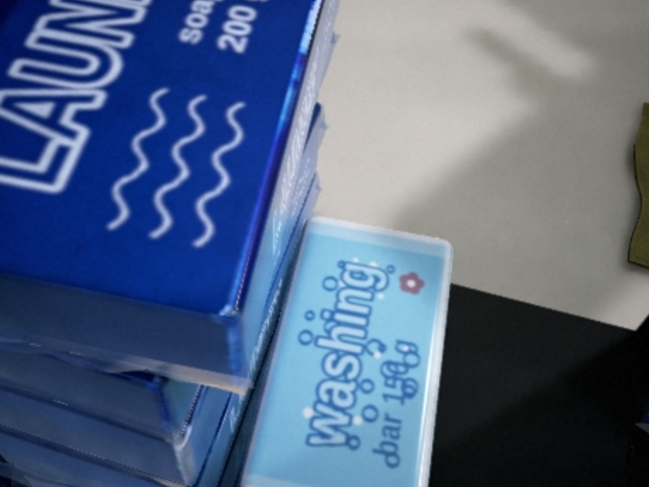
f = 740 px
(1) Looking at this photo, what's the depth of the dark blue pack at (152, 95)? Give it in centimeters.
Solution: About 14.0 cm.
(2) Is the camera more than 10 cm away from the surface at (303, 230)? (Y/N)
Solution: Y.
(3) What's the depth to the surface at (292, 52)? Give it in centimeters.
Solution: About 14.9 cm.
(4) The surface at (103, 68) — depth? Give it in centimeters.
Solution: About 14.4 cm.
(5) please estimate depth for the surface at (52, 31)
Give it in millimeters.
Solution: About 149 mm.
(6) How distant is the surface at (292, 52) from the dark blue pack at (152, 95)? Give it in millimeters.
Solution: About 29 mm.
